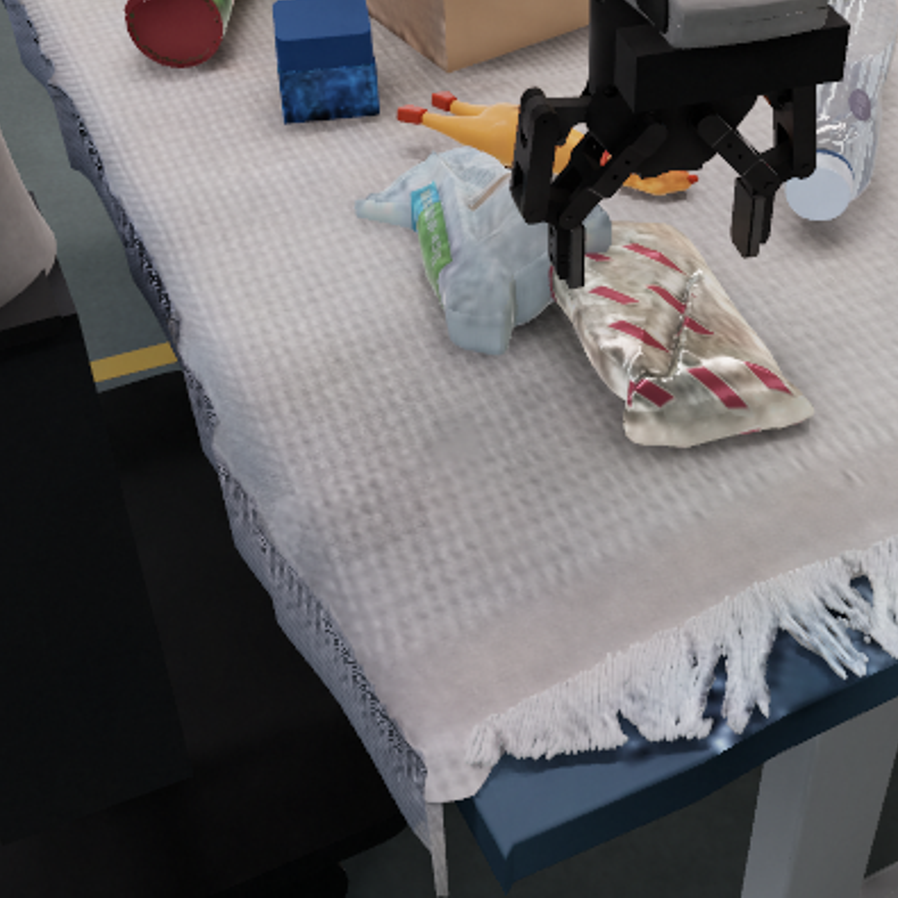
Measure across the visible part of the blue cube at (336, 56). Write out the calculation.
Real size ≈ 6.1 cm
Edge pixels: (277, 62), (372, 53)
Size in pixels = √((372 - 277)² + (62 - 53)²) = 95 px
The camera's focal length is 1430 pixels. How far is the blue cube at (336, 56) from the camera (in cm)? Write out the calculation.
Distance from the camera = focal length × real size / size in pixels = 1430 × 6.1 / 95 = 91.8 cm
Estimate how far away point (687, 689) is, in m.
0.574
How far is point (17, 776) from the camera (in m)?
0.983
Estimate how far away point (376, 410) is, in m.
0.717
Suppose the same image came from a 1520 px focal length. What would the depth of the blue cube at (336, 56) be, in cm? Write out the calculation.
Distance from the camera = focal length × real size / size in pixels = 1520 × 6.1 / 95 = 97.6 cm
